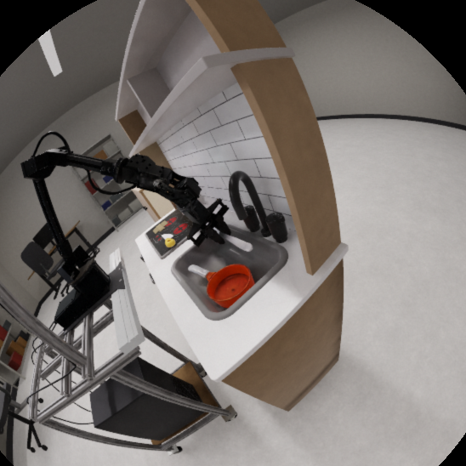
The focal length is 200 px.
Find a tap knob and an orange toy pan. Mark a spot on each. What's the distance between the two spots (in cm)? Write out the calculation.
Tap knob: at (280, 231), depth ≈ 33.5 cm
Orange toy pan: at (233, 287), depth ≈ 39.2 cm
Gap in the image plane ≈ 12.8 cm
Depth gap = 39.2 − 33.5 = 5.7 cm
Distance = √(gap in the image plane² + depth gap²) = √(12.8² + 5.7²) = 14.0 cm
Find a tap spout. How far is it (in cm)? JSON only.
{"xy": [234, 186], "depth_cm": 27.3}
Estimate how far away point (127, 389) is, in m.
0.419
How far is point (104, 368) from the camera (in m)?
0.298
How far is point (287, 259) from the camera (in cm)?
32.1
